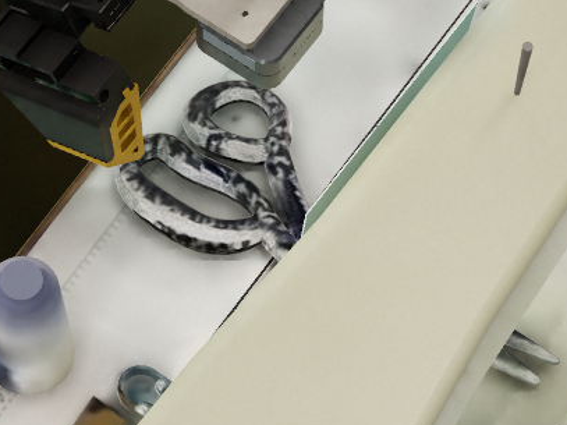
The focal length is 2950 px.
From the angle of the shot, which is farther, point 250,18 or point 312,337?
point 312,337

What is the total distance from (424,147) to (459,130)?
0.02 meters

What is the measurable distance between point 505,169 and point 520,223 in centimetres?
2.8

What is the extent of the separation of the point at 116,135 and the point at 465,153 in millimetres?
181

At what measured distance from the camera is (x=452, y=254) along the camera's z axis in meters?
1.32

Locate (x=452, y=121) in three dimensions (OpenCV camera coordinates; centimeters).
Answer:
(7.7, -4.1, 134.6)

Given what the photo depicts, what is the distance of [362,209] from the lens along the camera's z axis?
1325 mm

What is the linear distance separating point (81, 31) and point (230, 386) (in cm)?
17.5

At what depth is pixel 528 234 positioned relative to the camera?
1.32 metres

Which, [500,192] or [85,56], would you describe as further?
[500,192]

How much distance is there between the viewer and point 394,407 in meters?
1.29

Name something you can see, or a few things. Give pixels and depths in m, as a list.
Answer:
- scissors (197,112): 1.619 m
- thread cone (36,367): 1.533 m
- grey metal thread snips (151,372): 1.561 m

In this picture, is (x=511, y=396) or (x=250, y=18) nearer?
(x=250, y=18)

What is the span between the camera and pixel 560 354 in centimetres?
158.3

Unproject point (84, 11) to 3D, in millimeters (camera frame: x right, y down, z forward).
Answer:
(-82, -82, 1211)

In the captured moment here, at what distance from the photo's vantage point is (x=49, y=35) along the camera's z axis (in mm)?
1234

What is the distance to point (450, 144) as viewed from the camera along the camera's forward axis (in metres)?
1.34

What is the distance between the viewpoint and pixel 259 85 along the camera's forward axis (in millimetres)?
1203
